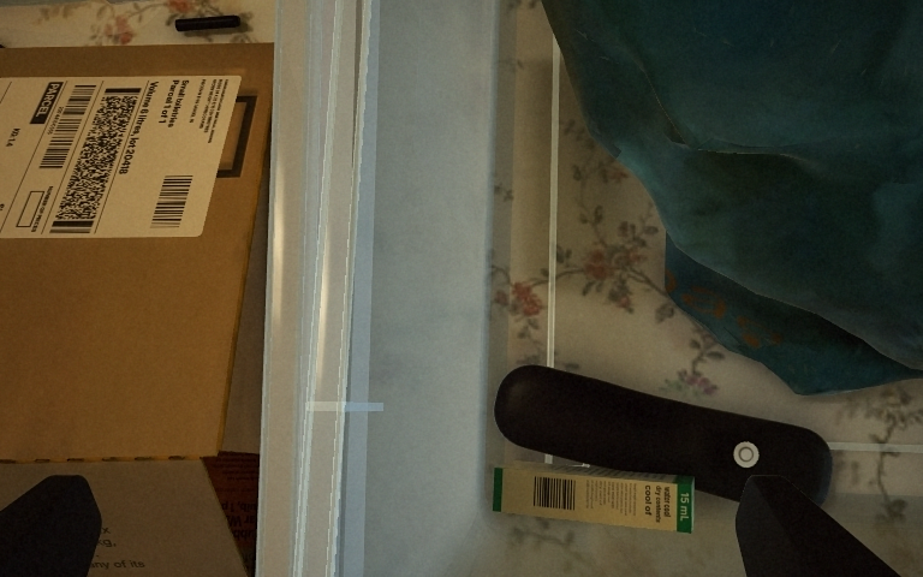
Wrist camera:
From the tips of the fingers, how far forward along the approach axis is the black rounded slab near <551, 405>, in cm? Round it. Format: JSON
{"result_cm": 24}
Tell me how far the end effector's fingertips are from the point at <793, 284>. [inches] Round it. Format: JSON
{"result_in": 8}
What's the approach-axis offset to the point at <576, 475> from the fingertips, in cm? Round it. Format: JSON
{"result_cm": 19}
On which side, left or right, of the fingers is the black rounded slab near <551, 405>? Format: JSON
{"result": "right"}
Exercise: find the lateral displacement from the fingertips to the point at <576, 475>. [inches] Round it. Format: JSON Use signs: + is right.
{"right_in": 3}
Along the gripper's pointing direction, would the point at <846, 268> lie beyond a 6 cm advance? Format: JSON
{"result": true}
